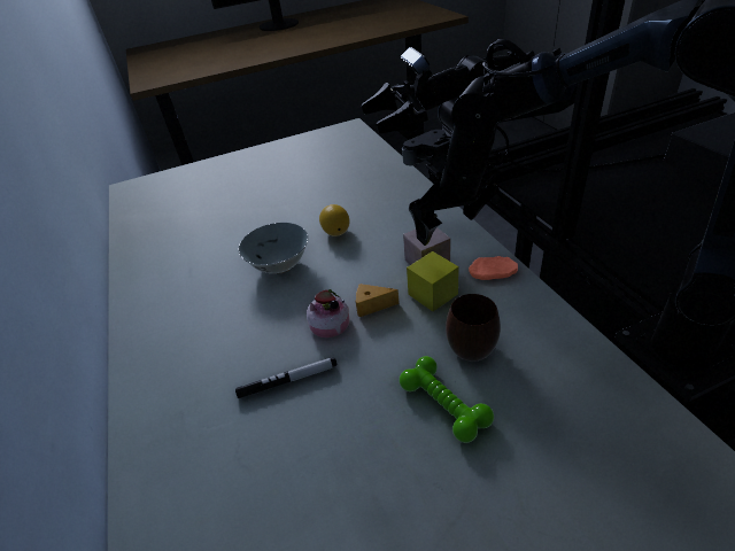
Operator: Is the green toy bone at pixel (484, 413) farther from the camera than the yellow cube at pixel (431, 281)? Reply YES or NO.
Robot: NO.
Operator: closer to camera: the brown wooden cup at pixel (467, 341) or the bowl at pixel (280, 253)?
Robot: brown wooden cup
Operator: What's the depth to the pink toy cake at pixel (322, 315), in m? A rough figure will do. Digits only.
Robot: 0.75
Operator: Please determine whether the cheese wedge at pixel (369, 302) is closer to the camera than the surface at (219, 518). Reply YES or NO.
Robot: NO.
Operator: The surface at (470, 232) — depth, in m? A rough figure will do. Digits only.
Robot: 0.94
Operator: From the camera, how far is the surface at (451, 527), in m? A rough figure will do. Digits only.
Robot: 0.53
